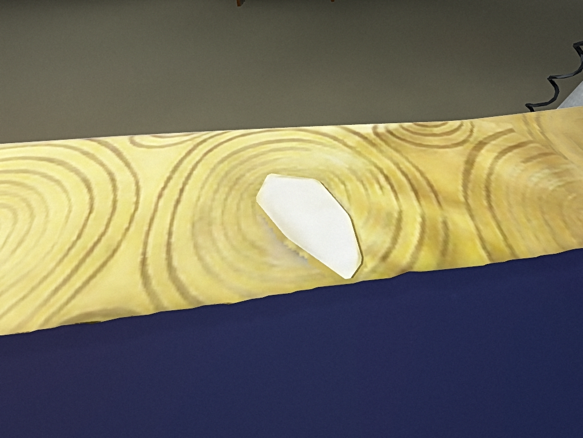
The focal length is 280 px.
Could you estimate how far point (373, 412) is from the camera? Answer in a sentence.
It's about 4.5 inches away.

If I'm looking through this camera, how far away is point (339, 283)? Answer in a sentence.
I'd estimate 5.9 inches.

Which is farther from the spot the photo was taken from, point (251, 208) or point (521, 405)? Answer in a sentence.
Point (251, 208) sits farther back.

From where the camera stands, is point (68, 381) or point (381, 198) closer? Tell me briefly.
Should be point (68, 381).

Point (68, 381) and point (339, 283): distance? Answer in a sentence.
I'd say 5.1 inches.

